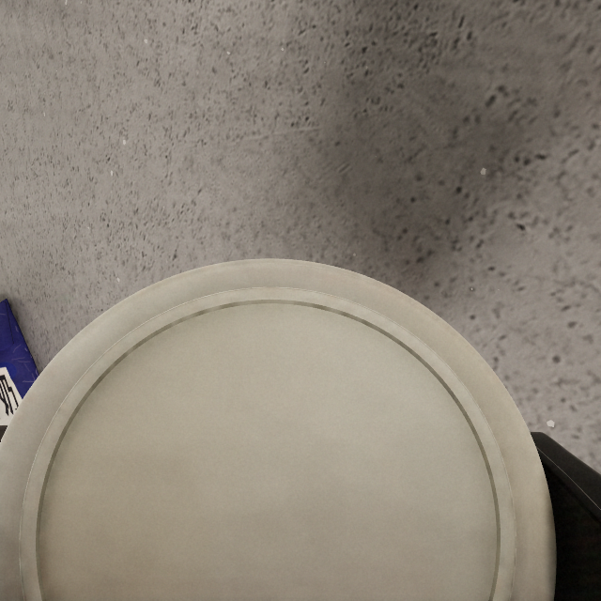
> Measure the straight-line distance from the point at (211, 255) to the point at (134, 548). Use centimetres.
29.0 cm
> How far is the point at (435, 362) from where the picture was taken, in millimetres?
99 mm
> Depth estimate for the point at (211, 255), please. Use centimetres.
37.3 cm
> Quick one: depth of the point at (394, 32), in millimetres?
274 mm
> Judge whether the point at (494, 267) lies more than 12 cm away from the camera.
yes
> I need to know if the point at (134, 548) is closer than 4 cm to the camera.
no
